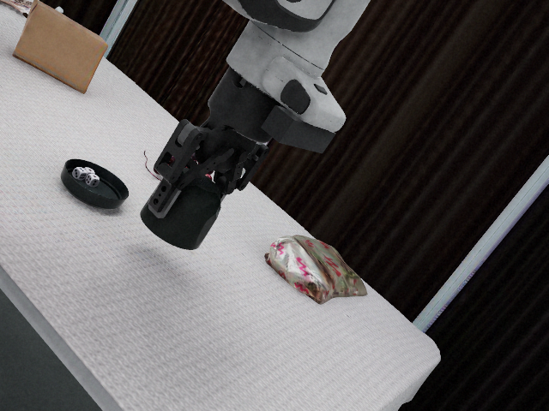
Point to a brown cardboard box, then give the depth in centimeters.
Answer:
(63, 44), 101.0 centimeters

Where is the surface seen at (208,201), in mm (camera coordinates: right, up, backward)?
(-69, 4, -663)

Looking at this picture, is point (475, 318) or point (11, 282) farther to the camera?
point (475, 318)

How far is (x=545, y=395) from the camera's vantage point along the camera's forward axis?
1.023m

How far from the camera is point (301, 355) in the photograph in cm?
71.8

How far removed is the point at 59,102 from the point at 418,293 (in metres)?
0.753

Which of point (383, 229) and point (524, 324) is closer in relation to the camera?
point (524, 324)

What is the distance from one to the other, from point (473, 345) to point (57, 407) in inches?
34.90

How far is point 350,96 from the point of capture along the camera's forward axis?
1285 millimetres

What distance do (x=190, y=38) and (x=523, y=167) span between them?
792 mm

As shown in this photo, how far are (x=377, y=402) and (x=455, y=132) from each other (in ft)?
2.127

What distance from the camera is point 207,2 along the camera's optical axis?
146.9 centimetres

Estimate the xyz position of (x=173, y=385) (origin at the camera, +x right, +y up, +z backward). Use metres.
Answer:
(-0.085, -0.153, -0.543)

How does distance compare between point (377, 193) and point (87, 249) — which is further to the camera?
point (377, 193)

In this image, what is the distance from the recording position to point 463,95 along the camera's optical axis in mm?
1206

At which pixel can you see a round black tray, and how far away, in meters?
[106, 192], 0.776 meters

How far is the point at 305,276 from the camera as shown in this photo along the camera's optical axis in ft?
2.865

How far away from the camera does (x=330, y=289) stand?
0.901 m

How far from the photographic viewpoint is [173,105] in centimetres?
150.6

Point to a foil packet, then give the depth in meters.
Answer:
(327,272), 0.917 meters
